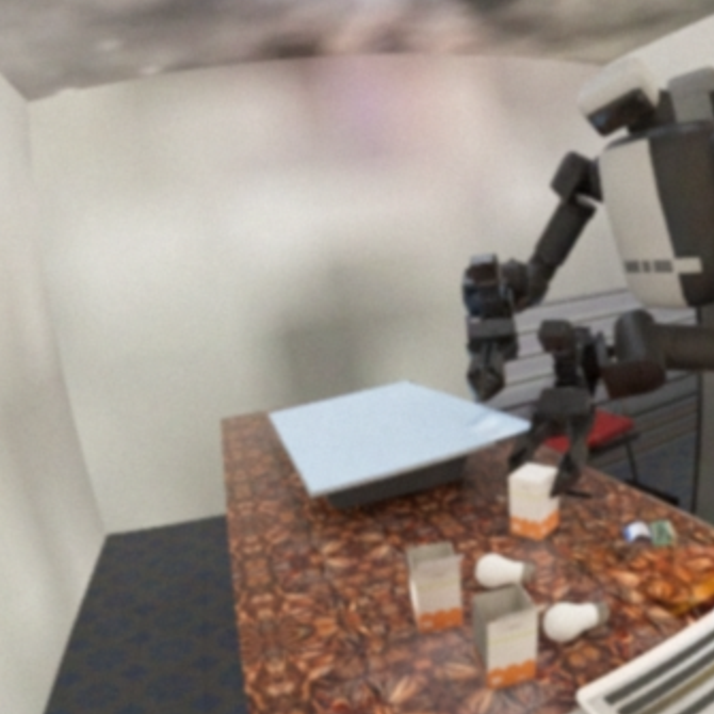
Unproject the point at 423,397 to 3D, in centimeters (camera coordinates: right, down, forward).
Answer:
(15.8, 9.7, 127.9)

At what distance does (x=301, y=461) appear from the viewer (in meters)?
0.945

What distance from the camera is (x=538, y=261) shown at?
1221mm

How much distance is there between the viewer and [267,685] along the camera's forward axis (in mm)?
485

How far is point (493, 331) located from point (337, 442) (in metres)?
0.375

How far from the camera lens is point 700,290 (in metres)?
0.833

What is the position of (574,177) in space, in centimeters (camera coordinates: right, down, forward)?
(47.6, -38.6, 106.1)

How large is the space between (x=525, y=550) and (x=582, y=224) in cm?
78.4

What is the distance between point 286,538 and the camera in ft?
2.693

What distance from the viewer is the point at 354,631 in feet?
1.856

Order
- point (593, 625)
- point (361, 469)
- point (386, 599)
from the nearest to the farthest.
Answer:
point (593, 625), point (386, 599), point (361, 469)

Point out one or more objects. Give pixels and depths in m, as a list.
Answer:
- pale blue flat panel [380, 437]: 1.002 m
- black strip [646, 700]: 0.365 m

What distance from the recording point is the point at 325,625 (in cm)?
58.4

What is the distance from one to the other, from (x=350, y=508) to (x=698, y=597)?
1.899 ft

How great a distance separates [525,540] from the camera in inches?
27.78

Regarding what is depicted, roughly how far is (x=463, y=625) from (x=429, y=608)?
0.051 metres

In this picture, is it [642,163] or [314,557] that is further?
[642,163]

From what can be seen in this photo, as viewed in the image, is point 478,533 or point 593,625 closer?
point 593,625
